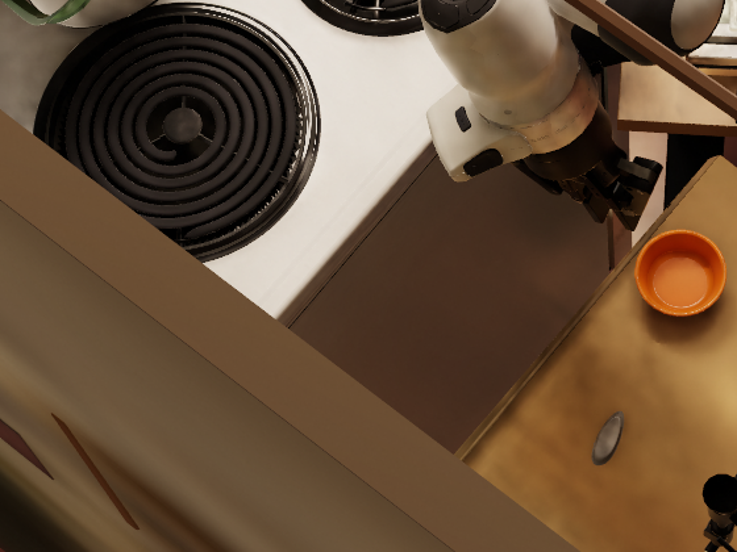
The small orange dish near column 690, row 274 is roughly eight centimetres across.
